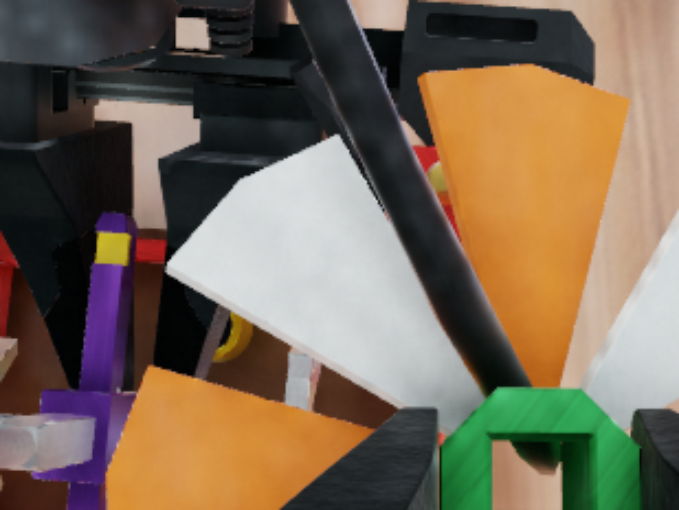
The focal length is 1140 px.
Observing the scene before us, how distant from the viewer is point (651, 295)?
0.371 ft

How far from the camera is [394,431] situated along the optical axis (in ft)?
0.329

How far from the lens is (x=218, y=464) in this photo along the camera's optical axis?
11.8 cm

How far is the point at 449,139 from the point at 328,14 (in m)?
0.025

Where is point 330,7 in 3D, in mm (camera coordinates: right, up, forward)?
(-1, 20, 95)

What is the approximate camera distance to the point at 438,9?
205mm

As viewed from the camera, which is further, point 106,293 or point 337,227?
point 106,293

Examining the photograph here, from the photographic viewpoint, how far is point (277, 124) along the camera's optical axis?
0.221 m

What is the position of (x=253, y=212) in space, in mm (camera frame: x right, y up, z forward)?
(-9, 4, 120)

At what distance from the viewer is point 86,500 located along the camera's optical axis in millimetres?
218

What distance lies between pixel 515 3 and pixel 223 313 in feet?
0.489

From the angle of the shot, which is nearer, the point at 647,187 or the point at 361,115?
the point at 361,115

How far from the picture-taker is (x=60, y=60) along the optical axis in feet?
0.540

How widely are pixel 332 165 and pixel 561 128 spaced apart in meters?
0.025

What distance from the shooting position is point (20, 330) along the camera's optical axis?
0.335 metres

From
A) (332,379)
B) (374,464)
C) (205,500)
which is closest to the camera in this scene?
(374,464)

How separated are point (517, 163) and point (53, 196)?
0.417 ft
